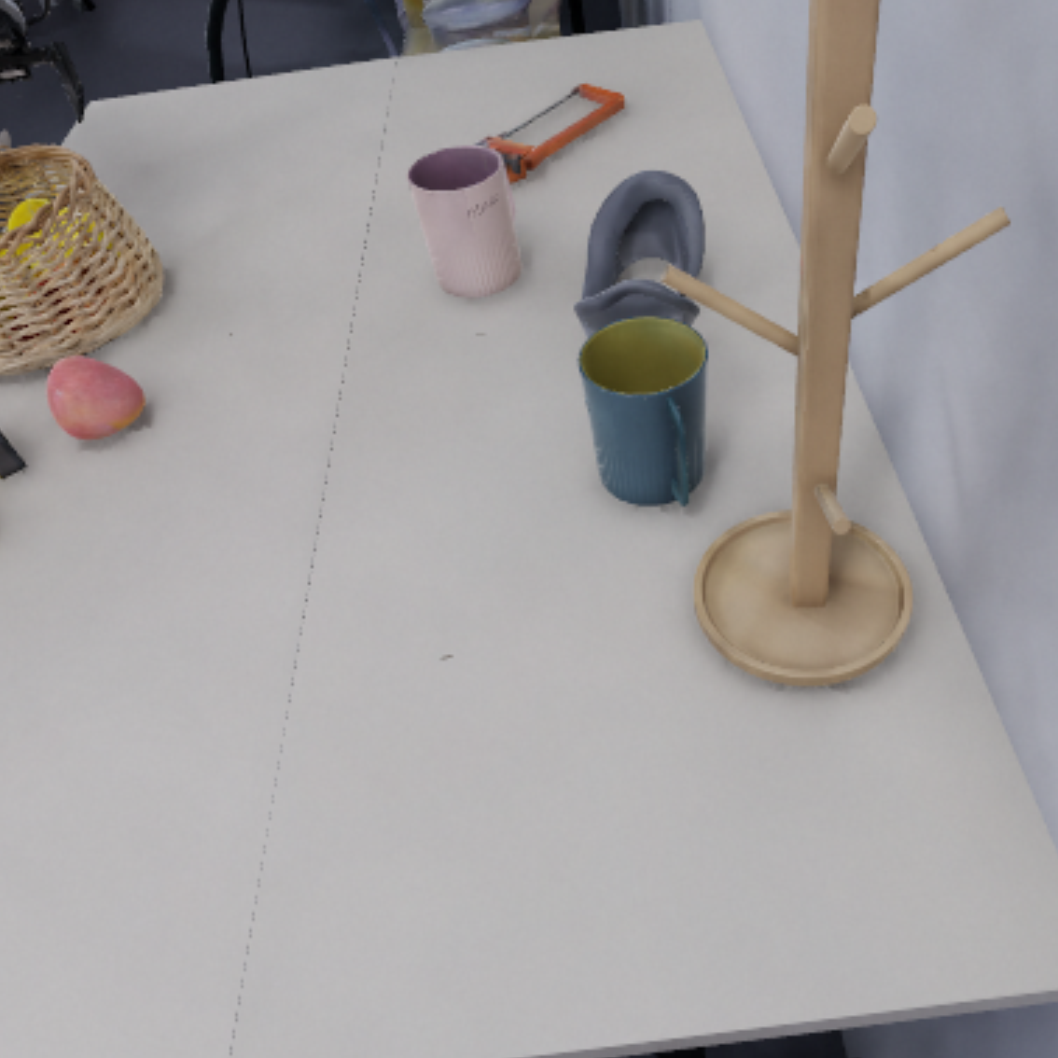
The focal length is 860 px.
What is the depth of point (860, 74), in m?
0.28
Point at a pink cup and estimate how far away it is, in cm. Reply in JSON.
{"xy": [452, 211], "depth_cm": 68.9}
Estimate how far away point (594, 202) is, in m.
0.84
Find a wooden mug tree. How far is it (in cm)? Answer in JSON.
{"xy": [818, 611], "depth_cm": 50.2}
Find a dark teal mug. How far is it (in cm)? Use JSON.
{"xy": [653, 443], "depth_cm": 53.2}
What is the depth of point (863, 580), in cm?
51.3
